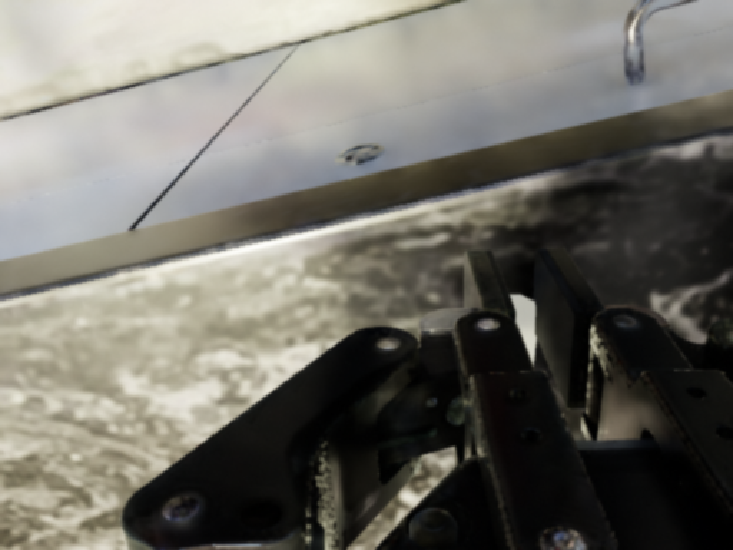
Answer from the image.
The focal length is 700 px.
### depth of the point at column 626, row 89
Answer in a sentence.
Its depth is about 27.8cm.

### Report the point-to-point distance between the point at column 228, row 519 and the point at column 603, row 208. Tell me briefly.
Around 12.2cm.

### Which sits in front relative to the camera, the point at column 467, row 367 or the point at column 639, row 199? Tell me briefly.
Going with the point at column 467, row 367.

